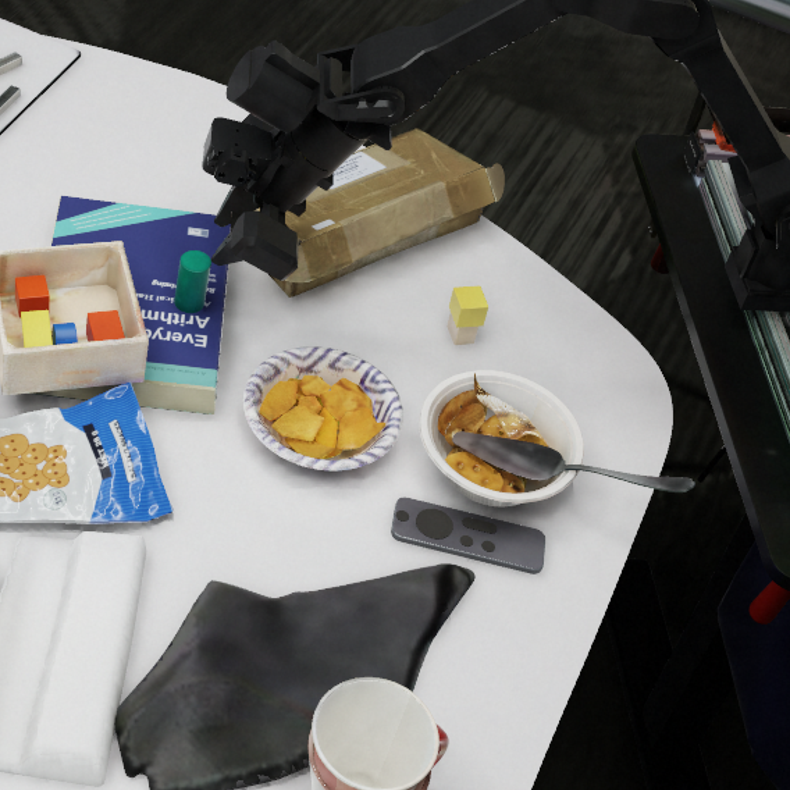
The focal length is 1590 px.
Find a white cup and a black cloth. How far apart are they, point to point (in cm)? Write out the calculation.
White cup: at (356, 729), depth ≈ 120.2 cm
Black cloth: at (238, 719), depth ≈ 127.6 cm
Gap across the image ≈ 9.1 cm
Depth gap = 127.6 - 120.2 = 7.4 cm
Distance = √(gap across the image² + depth gap²) = √(9.1² + 7.4²) = 11.7 cm
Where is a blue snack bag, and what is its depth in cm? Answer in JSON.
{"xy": [98, 461], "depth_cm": 143.2}
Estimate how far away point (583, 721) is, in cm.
218.1
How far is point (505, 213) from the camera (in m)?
2.95
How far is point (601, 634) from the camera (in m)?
2.29
